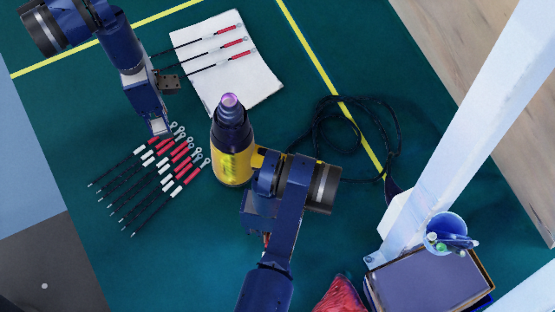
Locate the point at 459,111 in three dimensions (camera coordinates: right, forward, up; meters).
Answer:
(0.199, 0.844, 0.049)

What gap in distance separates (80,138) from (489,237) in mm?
785

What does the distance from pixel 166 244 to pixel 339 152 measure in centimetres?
36.6

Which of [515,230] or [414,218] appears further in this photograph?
[515,230]

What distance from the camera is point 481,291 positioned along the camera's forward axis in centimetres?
122.1

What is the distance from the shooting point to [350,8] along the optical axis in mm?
1588

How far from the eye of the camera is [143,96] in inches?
44.26

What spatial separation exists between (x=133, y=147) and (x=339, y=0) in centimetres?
52.4

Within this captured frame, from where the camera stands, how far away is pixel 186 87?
150.7cm

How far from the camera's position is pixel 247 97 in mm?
1497

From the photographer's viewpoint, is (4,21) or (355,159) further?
(4,21)

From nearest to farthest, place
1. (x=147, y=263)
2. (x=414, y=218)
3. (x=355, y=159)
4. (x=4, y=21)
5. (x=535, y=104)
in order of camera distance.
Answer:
(x=535, y=104) < (x=414, y=218) < (x=147, y=263) < (x=355, y=159) < (x=4, y=21)

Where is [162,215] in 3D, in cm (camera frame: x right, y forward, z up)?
(-21.0, 140.4, -10.8)

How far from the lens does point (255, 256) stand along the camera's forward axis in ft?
4.53

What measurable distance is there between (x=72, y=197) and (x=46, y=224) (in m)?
0.39

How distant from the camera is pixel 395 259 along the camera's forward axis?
1239 mm

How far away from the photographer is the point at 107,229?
1392mm
